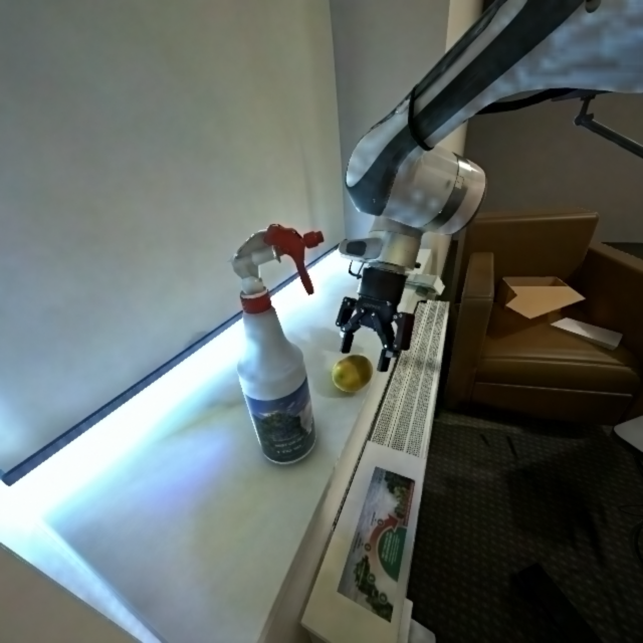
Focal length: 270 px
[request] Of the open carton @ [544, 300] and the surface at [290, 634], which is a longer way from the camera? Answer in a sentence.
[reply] The open carton @ [544, 300] is farther.
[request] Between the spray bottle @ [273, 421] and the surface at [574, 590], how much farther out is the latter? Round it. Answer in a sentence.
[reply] That's about 0.46 metres.
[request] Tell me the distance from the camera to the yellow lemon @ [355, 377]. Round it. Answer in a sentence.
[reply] The depth is 0.47 metres.
